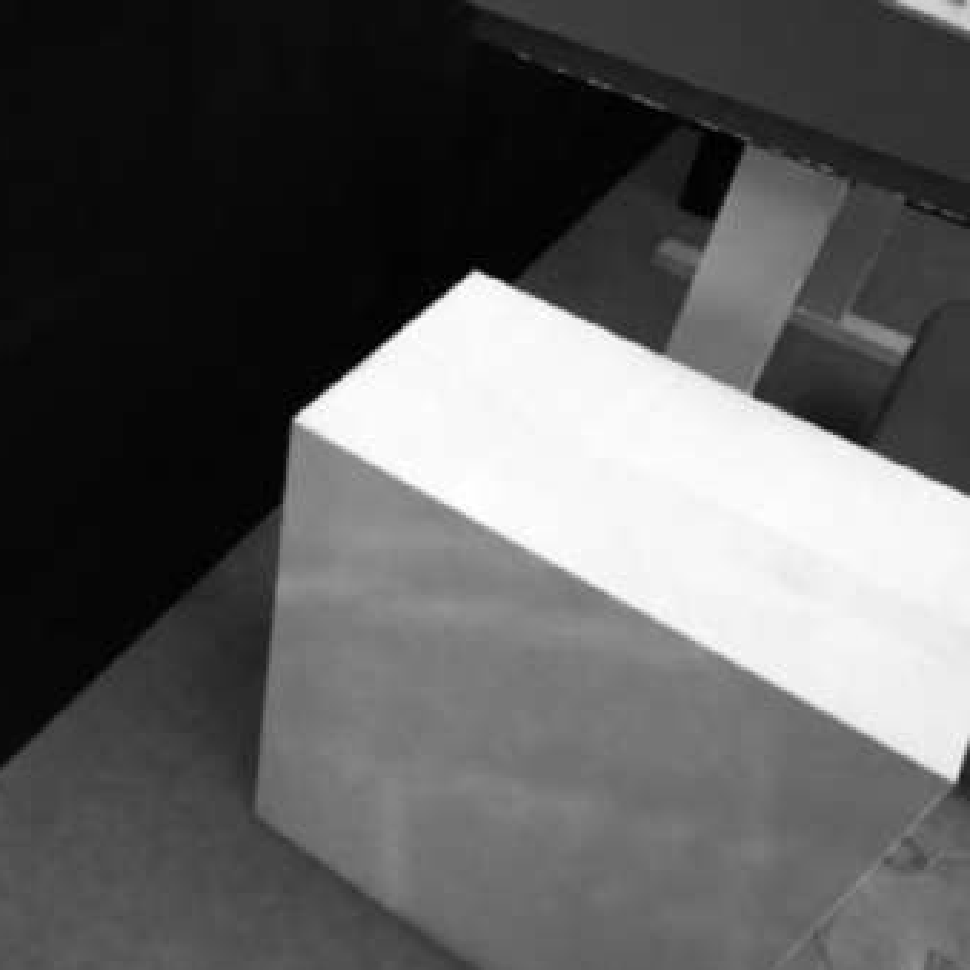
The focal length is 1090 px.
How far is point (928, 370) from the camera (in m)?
1.42
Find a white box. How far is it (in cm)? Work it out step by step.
Position in the image: (685, 679)
Edge pixels: (280, 541), (910, 829)
Apparent size = sqrt((910 - 280)^2 + (829 - 541)^2) = 693 px
Physical size: about 48.6 cm
Distance from the camera = focal length * physical size / apparent size = 1090 * 48.6 / 693 = 76.4 cm
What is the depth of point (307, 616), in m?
0.93
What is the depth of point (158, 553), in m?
1.43
